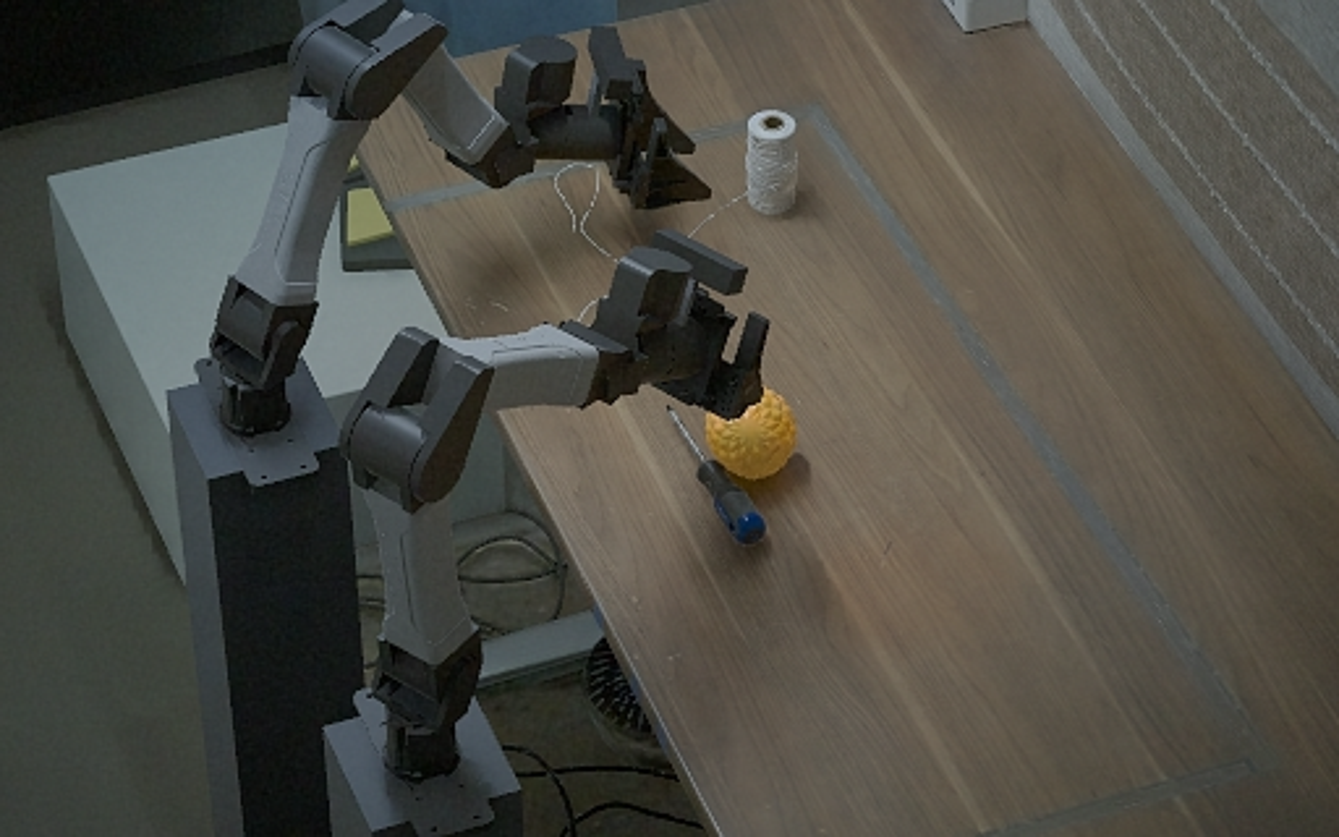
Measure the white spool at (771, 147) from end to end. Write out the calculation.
True span ~ 10.8 cm
Edges: (771, 109), (771, 213)
Span in the image = 213 - 109 = 104 px
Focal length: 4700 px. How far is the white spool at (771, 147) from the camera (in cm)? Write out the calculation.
Distance = focal length * true span / span in the image = 4700 * 10.8 / 104 = 488.1 cm
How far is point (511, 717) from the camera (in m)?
5.47
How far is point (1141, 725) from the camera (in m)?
4.21
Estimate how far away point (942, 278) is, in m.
4.70
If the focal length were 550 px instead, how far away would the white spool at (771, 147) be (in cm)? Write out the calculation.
Distance = focal length * true span / span in the image = 550 * 10.8 / 104 = 57.1 cm
